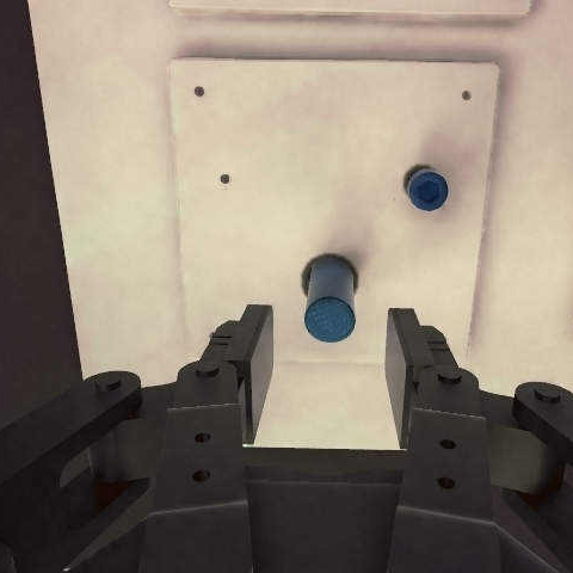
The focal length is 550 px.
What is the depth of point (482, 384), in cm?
23.0
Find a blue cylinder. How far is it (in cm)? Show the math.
Location: (324, 295)
Edge pixels: (306, 300), (354, 300)
Size in pixels = 354 - 306 = 48 px
True size ≈ 1.5 cm
Depth = focal length · true size / size in pixels = 550 · 1.5 / 48 = 17.2 cm
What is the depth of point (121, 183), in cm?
20.3
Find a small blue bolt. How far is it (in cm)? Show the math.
Location: (429, 185)
Edge pixels: (413, 203), (440, 175)
Size in pixels = √((440 - 413)² + (203 - 175)²) = 39 px
True size ≈ 1.2 cm
Depth = focal length · true size / size in pixels = 550 · 1.2 / 39 = 16.9 cm
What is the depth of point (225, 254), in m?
0.203
